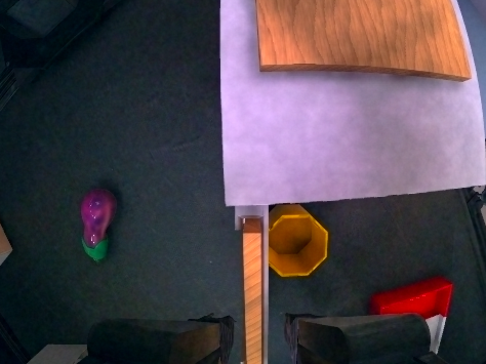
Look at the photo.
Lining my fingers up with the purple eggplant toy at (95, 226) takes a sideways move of 0.16 meters to the left.
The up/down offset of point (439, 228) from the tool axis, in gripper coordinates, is 0.02 meters up.
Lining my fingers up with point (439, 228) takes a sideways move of 0.22 meters to the right.
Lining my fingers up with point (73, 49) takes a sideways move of 0.23 meters to the left.
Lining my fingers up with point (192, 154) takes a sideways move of 0.07 meters to the left.
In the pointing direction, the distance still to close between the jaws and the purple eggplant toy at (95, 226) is 0.11 meters.
